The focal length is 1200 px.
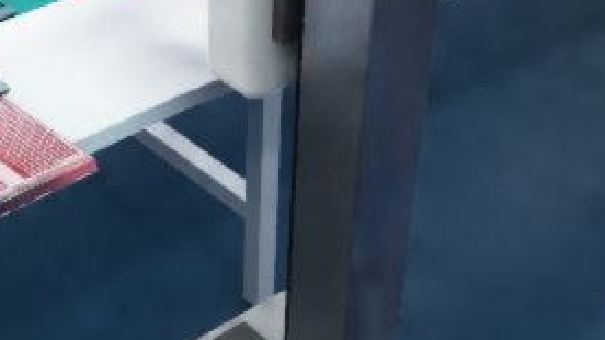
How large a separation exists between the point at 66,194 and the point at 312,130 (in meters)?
1.274

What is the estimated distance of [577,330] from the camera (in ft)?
7.336

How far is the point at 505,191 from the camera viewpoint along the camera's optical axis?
256.4 centimetres

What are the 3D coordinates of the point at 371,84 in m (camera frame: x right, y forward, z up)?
(0.070, 1.229, 0.087)

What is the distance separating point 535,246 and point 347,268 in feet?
3.694

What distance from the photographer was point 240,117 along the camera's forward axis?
2747 mm

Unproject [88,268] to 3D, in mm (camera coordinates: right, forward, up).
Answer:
(-413, 2305, -191)

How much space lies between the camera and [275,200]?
211.7 centimetres

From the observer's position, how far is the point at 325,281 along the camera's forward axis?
4.654 feet

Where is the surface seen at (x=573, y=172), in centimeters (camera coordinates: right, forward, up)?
(58.0, 263.1, -0.5)

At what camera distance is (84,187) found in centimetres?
251.0

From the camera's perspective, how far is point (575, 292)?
231.8 centimetres

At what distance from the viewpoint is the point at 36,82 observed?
1451 mm

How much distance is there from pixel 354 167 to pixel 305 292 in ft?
0.758

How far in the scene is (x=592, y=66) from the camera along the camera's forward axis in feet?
9.803
